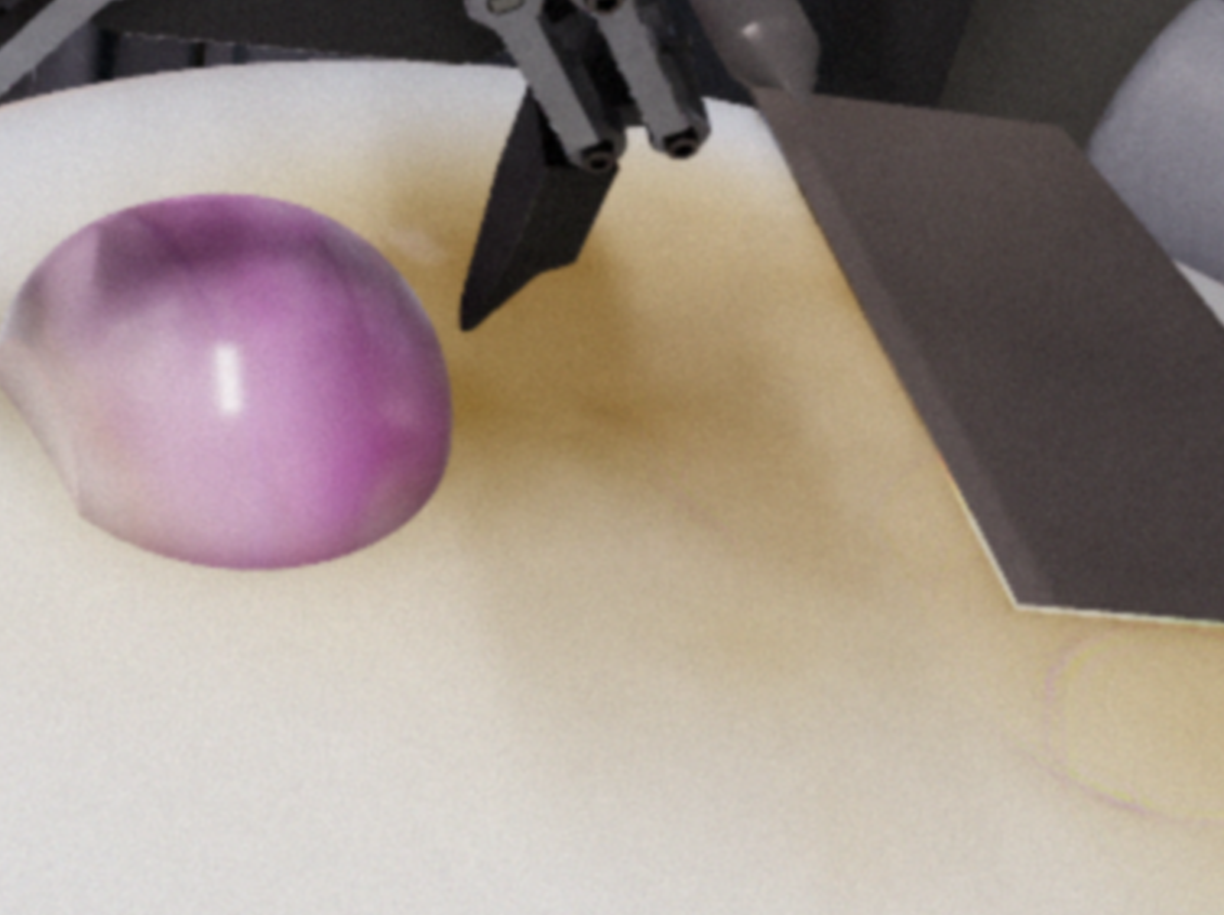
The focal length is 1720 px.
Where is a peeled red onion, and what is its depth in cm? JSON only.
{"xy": [157, 378], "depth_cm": 28.8}
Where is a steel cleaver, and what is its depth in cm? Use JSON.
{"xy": [1050, 455], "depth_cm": 35.7}
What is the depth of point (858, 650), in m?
0.300
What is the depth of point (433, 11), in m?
0.243
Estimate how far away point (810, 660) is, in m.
0.296
